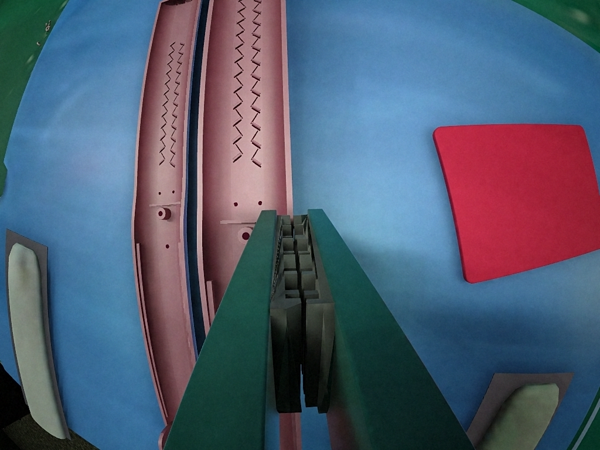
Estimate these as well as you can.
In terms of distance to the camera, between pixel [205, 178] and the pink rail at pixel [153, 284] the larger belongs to the pink rail at pixel [153, 284].
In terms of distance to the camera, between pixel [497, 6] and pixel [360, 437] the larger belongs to pixel [497, 6].
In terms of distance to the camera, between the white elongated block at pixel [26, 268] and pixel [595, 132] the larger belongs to the white elongated block at pixel [26, 268].
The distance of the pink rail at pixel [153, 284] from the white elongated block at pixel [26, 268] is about eleven centimetres.
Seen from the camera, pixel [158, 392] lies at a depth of twelve centimetres.
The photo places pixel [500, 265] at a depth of eleven centimetres.
